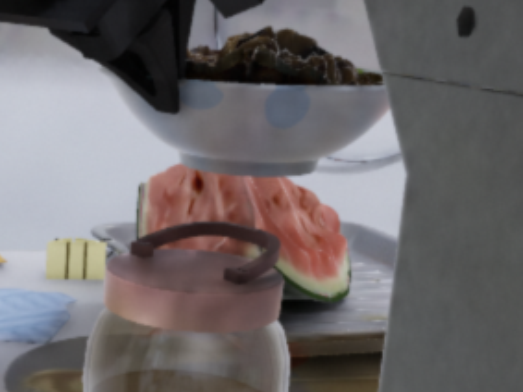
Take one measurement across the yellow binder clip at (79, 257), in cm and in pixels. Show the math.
True size ~ 5.2 cm
Endpoints: (46, 257), (107, 257)
Apparent size = 107 - 46 = 61 px
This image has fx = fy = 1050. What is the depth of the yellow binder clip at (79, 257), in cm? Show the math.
Depth = focal length * true size / apparent size = 1050 * 5.2 / 61 = 89.5 cm
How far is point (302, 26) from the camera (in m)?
1.16
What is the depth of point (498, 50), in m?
0.24
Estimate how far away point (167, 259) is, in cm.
56.1
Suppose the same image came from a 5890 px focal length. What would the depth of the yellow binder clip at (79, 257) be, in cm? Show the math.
Depth = focal length * true size / apparent size = 5890 * 5.2 / 61 = 502.1 cm
